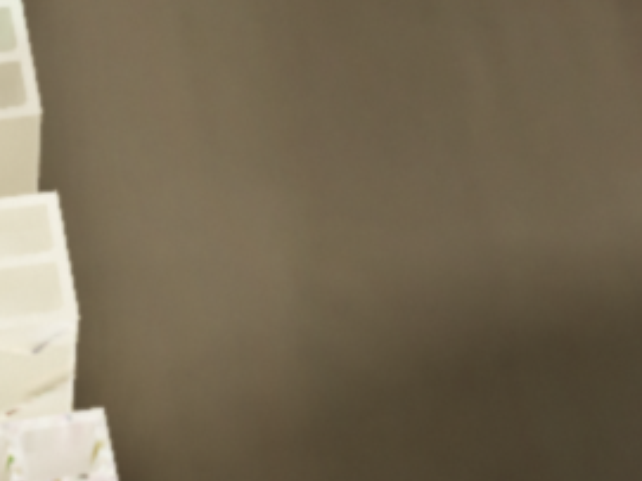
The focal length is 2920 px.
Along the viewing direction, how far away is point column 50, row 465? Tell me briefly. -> About 268 mm from the camera.
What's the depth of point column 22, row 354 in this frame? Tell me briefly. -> Somewhere near 276 mm.
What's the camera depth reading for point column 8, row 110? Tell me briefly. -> Maybe 281 mm.
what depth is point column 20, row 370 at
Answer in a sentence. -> I'd say 279 mm.
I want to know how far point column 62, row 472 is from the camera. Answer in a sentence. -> It's about 268 mm away.
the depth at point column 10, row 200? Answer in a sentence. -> Point column 10, row 200 sits about 276 mm away.
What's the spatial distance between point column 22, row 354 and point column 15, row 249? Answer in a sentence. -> It comes to 10 mm.
